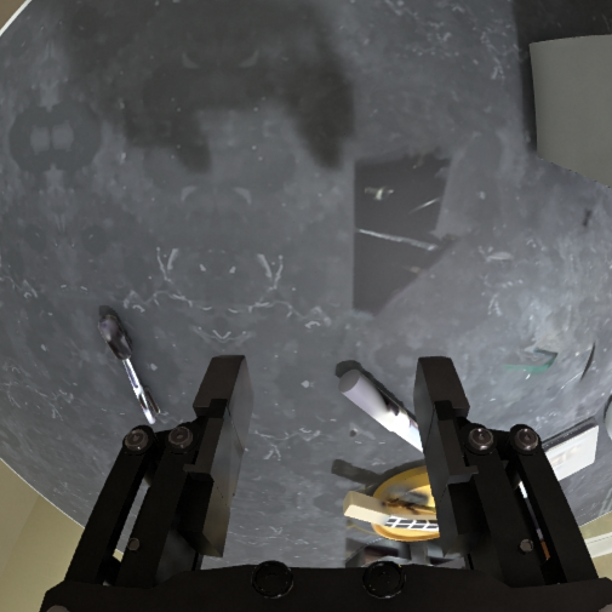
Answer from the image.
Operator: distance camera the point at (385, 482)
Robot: around 10.3 inches
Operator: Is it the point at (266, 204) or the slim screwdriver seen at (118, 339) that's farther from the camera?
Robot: the slim screwdriver seen at (118, 339)
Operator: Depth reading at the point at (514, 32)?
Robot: around 4.4 inches
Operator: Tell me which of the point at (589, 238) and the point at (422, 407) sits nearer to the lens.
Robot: the point at (422, 407)
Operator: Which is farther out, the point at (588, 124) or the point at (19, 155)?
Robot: the point at (19, 155)
